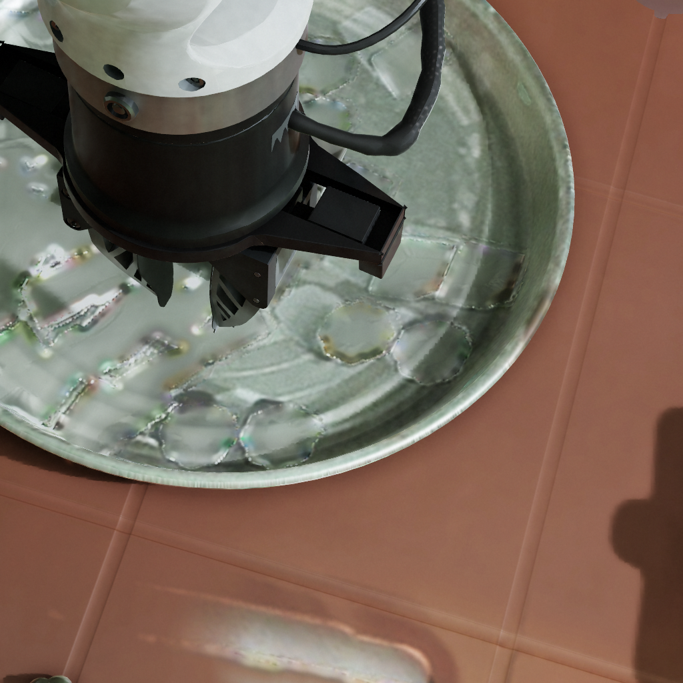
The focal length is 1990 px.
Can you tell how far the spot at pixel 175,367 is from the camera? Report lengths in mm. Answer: The camera is 781 mm from the spot at pixel 175,367.
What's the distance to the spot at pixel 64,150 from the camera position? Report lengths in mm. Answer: Close to 632 mm.
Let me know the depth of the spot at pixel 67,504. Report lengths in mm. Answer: It's roughly 751 mm from the lens.
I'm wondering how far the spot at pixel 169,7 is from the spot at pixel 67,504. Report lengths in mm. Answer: Close to 305 mm.
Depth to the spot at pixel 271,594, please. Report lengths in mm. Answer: 739 mm.
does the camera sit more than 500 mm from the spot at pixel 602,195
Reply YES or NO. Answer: YES.
